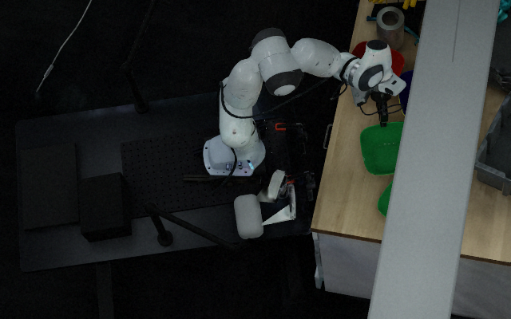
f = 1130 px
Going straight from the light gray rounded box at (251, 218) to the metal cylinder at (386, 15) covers 0.91 m.
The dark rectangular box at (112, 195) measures 0.18 m across.
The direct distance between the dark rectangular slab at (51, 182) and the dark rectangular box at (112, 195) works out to 0.28 m.
